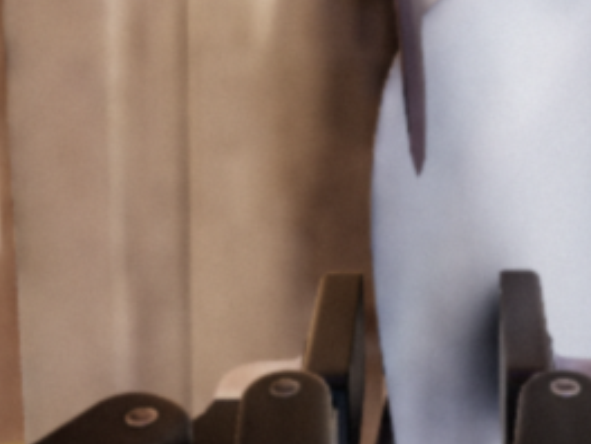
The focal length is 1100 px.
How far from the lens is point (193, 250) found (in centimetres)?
18.9

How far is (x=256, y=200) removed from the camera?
0.206 m

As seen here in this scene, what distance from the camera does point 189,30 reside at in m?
0.178

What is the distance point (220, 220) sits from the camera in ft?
0.640

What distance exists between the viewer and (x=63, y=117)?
0.167 m

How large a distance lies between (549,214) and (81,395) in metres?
0.084

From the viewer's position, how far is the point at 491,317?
0.180m

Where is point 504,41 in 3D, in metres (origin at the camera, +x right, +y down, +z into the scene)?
(0.037, -0.032, 0.191)

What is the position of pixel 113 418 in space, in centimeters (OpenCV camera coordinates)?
(-2.3, 2.5, 14.6)

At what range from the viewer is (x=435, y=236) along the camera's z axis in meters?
0.172

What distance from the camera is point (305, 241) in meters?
0.226

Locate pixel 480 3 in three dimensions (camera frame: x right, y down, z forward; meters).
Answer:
(0.032, -0.038, 0.189)

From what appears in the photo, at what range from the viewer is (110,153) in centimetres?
16.5
